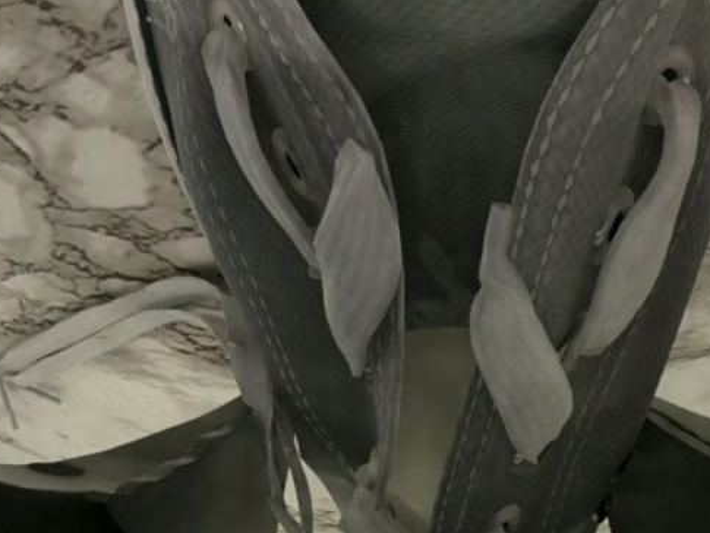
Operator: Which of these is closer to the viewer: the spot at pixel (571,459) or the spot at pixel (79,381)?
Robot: the spot at pixel (571,459)
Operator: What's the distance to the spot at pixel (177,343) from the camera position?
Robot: ~0.15 metres
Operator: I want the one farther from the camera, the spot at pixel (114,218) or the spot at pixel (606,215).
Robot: the spot at pixel (114,218)
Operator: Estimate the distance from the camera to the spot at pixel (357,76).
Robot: ~0.07 metres
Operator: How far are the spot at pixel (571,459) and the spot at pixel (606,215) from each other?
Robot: ~0.05 metres
